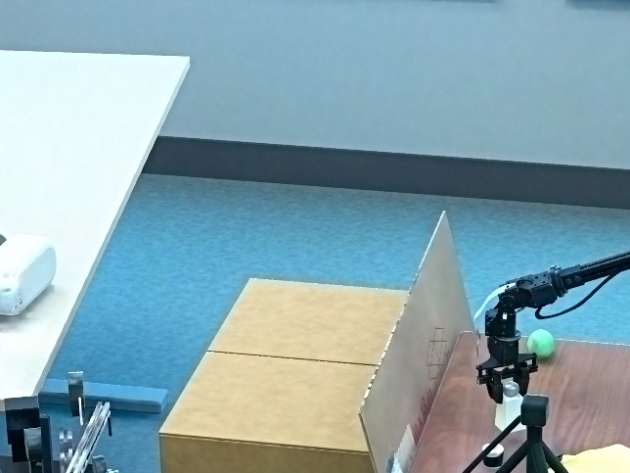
**Question:** depth of pixel column 435, row 419
Report lengths in m. Answer in a sentence.
**Answer:** It's 4.23 meters away.

**Question:** For pixel column 499, row 461 and pixel column 8, row 205, whose distance to the camera is larger? Answer in a sentence.
**Answer:** Pixel column 8, row 205 is farther.

**Question:** Tell me the distance from the viewpoint to pixel column 88, row 84. Report lengths in m. Tell me briefly.
**Answer:** 5.49 meters or so.

**Question:** Tell me how far into the scene pixel column 182, row 397 sits, measured from the camera. Report lengths in m. Tell me briefly.
**Answer:** 4.32 meters or so.

**Question:** What is the depth value of pixel column 454, row 354 (m)? Tell me briefly.
**Answer:** Depth: 4.43 meters.

**Question:** what is distance of pixel column 137, row 466 to the camera
Report lengths in m. Tell me briefly.
**Answer:** Looks like 5.54 meters.

**Question:** Let me check the distance from pixel column 499, row 461 to pixel column 88, row 84. Report lengths in m. Tell me briefly.
**Answer:** About 1.70 meters apart.

**Question:** Give an estimate of the distance between pixel column 137, row 466 and pixel column 454, row 354. Report lengths in m. Tell me briefly.
**Answer:** Roughly 1.28 meters.

